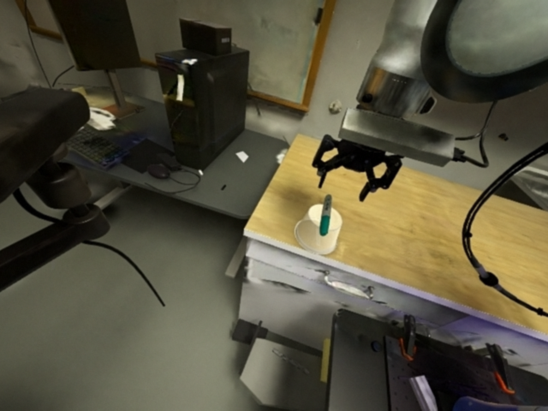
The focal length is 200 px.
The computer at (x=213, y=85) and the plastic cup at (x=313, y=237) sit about 27in from each other.
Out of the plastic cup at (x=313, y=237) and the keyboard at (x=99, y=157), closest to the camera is the plastic cup.
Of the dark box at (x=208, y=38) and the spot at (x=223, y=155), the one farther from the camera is the spot at (x=223, y=155).
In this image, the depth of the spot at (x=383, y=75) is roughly 9in.
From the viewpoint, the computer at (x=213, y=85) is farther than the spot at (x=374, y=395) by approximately 13in.
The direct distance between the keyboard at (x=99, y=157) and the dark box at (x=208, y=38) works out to 25in.
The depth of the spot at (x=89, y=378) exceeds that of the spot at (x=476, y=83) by 31in.
